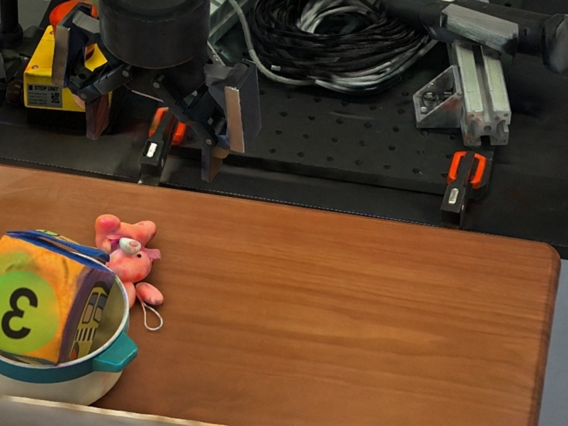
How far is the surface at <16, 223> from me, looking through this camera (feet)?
6.2 ft.
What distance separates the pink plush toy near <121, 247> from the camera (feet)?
6.0 ft.
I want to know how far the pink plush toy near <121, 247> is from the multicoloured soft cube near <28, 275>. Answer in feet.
0.5 ft.
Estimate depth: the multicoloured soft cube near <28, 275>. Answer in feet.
5.6 ft.
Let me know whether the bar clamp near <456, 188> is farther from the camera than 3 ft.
Yes.
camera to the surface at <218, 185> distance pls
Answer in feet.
6.6 ft.
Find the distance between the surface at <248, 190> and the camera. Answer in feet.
6.6 ft.
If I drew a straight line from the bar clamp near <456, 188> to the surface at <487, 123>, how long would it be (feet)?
0.3 ft.
